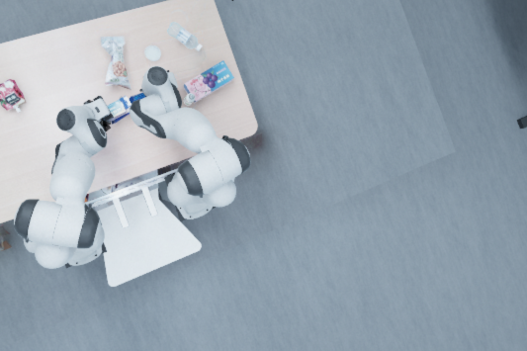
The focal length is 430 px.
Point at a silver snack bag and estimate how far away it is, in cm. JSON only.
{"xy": [111, 43], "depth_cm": 185.1}
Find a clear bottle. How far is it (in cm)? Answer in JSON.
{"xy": [178, 32], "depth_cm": 188.4}
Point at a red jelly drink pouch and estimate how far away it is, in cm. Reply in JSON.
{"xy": [6, 92], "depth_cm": 174.1}
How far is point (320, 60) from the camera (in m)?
2.857
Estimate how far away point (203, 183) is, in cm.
119.7
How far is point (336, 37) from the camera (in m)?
2.894
